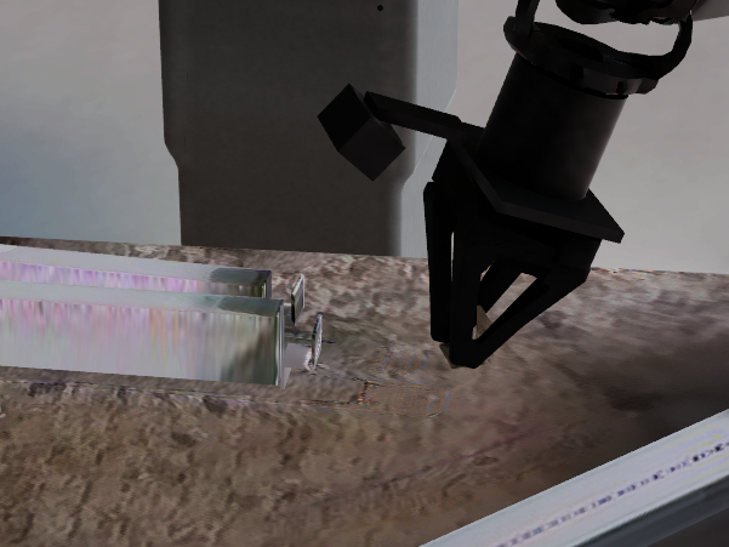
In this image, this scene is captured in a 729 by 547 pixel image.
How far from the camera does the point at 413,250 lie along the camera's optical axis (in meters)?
1.734

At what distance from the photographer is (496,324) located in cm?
115.6

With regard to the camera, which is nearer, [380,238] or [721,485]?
[721,485]

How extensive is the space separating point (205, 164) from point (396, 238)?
0.478 ft

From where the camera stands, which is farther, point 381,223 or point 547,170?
point 381,223

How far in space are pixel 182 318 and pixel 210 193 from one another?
0.385 m

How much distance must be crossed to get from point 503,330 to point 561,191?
0.081 m

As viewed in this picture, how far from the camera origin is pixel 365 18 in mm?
1608

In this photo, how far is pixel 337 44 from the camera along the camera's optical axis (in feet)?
5.320

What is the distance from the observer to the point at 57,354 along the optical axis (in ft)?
4.412

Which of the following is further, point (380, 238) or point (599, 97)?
point (380, 238)

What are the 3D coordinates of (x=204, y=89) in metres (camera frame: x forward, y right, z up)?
(1.662, -0.112, 0.129)

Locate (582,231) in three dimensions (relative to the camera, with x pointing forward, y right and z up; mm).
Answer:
(1102, 101, 20)

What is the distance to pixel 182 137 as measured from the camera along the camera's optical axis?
1.684m

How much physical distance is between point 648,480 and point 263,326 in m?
0.297

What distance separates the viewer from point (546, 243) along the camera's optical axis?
3.691 ft

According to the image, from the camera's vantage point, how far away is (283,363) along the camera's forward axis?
4.349 feet

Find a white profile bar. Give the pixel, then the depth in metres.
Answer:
[159,326], 1.327 metres
